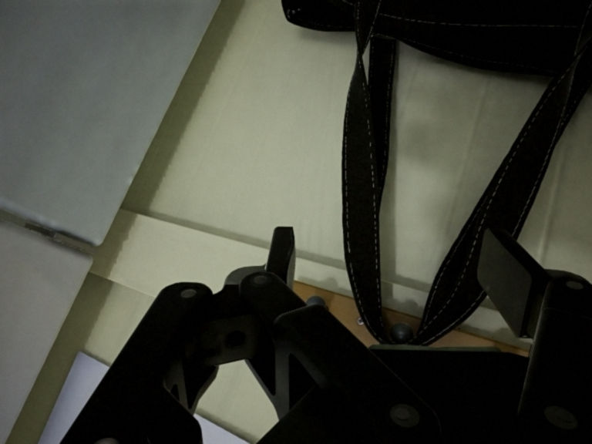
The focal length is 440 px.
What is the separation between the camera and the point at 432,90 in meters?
0.498

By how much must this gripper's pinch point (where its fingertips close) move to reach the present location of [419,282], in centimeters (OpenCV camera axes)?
(8.6, 5.0, 25.2)

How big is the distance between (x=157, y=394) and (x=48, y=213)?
438mm

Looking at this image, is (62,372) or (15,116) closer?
(15,116)

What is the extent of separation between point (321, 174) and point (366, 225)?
0.463ft

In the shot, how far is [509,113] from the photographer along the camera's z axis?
1.487ft

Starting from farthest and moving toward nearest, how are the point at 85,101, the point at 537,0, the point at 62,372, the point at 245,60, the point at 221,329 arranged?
the point at 245,60 > the point at 62,372 > the point at 85,101 > the point at 537,0 > the point at 221,329

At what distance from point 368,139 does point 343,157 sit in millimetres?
29

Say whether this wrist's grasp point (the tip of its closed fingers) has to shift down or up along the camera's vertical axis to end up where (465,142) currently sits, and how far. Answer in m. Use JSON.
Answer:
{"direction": "up", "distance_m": 0.091}

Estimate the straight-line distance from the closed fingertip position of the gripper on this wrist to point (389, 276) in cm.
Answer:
27.6

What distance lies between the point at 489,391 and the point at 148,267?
1.637ft

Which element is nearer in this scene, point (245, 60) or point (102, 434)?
point (102, 434)

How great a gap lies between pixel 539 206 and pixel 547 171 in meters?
0.038

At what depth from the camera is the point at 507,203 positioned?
0.343 m

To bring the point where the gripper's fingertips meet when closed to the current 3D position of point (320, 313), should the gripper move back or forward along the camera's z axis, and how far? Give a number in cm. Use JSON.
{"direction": "back", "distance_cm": 7.3}

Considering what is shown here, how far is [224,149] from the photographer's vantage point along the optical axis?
585 millimetres

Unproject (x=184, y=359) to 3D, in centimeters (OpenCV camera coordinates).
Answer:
(-3.0, 3.7, 11.7)

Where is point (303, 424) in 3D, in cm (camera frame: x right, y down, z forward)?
(0.1, 3.6, 7.9)

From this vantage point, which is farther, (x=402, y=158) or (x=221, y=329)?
(x=402, y=158)

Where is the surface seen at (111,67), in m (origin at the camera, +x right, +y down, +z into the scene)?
(-0.203, -0.170, 0.482)

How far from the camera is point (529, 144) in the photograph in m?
0.345

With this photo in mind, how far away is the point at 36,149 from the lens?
43.0cm

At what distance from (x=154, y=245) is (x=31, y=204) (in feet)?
0.478

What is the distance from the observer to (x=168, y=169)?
2.003ft

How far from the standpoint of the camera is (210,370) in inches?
4.73

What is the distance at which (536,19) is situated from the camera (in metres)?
0.397

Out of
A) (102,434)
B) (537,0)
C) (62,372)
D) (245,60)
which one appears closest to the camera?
(102,434)
